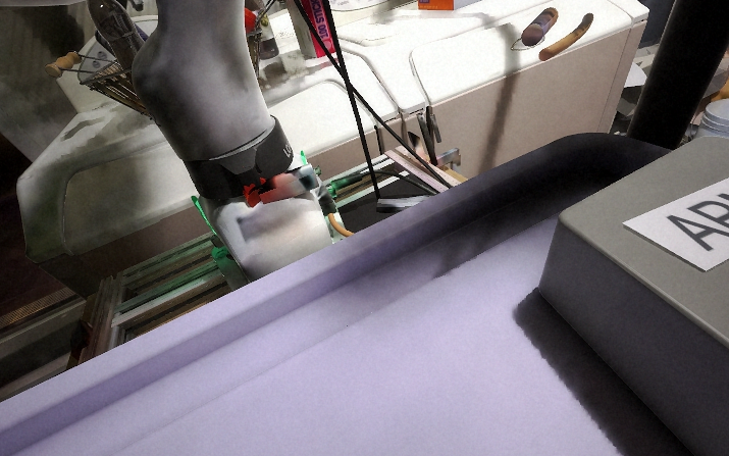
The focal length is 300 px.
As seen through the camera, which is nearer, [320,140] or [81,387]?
[81,387]

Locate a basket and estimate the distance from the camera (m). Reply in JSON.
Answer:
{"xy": [68, 61], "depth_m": 0.593}

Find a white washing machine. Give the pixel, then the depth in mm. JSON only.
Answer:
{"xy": [361, 31], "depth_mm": 800}

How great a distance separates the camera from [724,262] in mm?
99

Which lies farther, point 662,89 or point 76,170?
point 76,170

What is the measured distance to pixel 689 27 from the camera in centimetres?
19.5

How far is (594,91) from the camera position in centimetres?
78.7

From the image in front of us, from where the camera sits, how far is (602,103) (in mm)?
826

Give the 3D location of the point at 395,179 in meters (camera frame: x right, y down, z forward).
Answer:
(0.048, -0.077, 0.478)

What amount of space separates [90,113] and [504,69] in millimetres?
1033

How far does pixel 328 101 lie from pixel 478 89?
1.039 feet

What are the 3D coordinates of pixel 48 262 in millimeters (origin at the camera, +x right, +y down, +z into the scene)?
(-512, 56, 494)

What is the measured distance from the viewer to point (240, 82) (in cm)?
28.7

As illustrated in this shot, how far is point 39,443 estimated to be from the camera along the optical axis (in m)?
0.162

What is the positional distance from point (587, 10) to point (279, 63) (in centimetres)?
74.8

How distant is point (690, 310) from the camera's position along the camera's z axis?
9.0cm

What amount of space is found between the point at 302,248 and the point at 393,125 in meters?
0.401

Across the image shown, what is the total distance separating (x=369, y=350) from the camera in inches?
6.15

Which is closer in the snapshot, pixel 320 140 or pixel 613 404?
pixel 613 404
